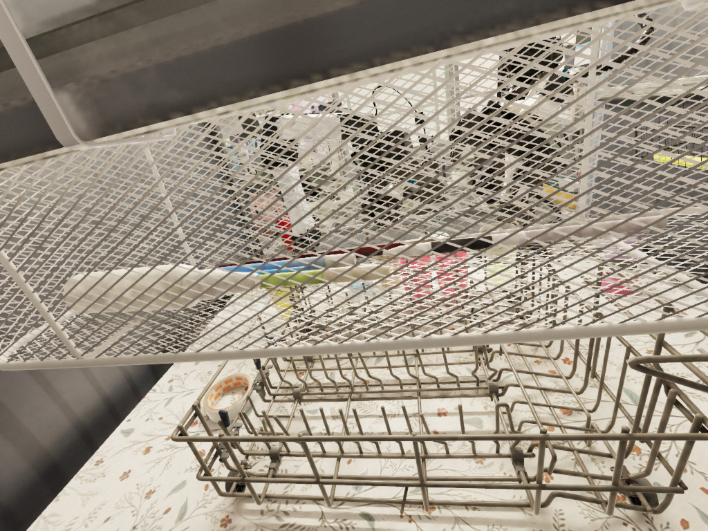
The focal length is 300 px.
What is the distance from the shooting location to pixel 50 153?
6.9 centimetres

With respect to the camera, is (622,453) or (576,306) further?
(576,306)

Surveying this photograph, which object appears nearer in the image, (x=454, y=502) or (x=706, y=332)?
(x=706, y=332)

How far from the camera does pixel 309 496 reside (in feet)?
1.183

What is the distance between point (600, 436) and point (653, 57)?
0.918 m

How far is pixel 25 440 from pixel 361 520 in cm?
54.2

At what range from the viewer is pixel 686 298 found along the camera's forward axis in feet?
1.935

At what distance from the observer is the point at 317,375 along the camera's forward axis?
1.955ft

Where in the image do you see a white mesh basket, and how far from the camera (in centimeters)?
(609, 329), 10.1 centimeters

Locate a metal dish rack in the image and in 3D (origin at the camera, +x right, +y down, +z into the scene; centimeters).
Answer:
(645,491), at (25.1, 19.4, 26.0)

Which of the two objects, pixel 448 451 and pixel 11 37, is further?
pixel 448 451

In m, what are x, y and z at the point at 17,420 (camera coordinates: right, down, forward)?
(-0.524, 0.241, 0.471)

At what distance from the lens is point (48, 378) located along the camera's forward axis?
1.688ft

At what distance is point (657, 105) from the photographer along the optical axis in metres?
0.076

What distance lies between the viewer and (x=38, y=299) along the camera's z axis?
0.131m

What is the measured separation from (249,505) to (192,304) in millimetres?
384

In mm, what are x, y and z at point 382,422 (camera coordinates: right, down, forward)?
(45, 247, 477)

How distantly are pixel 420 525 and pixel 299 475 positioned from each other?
0.155 metres

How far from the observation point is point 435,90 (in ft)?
0.264
